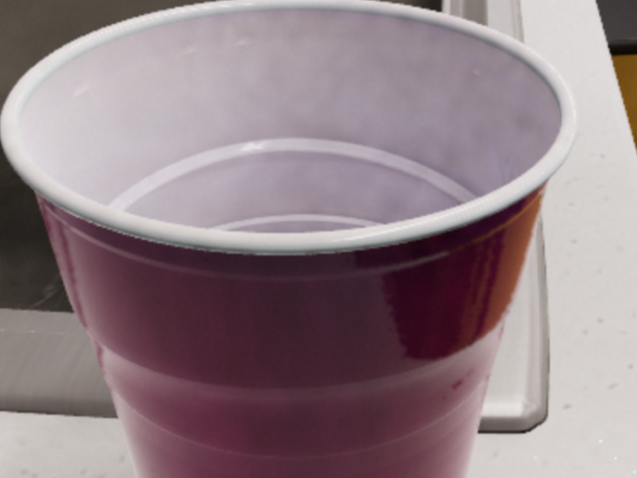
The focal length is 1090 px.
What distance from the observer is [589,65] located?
487 mm

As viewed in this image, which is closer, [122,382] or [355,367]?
[355,367]

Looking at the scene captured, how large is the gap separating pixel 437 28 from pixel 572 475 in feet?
0.404

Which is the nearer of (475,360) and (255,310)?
(255,310)

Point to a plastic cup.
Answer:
(333, 309)

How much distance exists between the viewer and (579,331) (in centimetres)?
31.8

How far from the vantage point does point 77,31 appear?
26.51 inches

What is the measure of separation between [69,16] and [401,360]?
55.9 centimetres

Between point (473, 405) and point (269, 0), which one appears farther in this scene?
point (269, 0)

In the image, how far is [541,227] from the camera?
36.8 cm

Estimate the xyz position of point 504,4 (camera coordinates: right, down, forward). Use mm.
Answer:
(92, -116, 539)

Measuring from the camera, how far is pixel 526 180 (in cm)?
14.9

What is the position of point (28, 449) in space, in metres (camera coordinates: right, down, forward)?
(-0.074, 0.054, 0.278)

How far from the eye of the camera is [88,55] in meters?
0.196

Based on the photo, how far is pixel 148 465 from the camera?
18.8cm

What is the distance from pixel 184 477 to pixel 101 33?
0.265ft

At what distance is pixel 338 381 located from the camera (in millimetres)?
156
